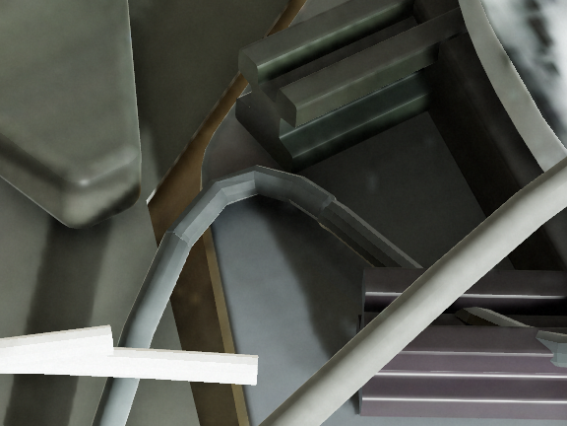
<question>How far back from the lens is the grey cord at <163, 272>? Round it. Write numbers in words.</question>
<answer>Seventeen inches.</answer>
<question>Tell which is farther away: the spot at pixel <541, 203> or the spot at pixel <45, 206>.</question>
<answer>The spot at pixel <45, 206>.</answer>
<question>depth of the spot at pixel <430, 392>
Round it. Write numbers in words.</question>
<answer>Sixteen inches.</answer>
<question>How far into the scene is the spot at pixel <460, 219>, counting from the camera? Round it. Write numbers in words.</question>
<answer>Eighteen inches.</answer>
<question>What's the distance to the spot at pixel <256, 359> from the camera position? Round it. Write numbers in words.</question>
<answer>Sixteen inches.</answer>
